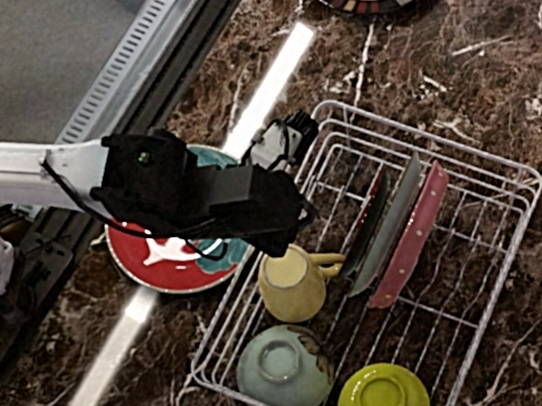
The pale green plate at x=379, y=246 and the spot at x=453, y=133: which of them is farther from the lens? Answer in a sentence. The spot at x=453, y=133 sits farther back.
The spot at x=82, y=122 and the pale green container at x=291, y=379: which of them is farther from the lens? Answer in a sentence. The spot at x=82, y=122 sits farther back.
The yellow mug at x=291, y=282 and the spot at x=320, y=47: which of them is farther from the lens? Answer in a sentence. The spot at x=320, y=47 sits farther back.
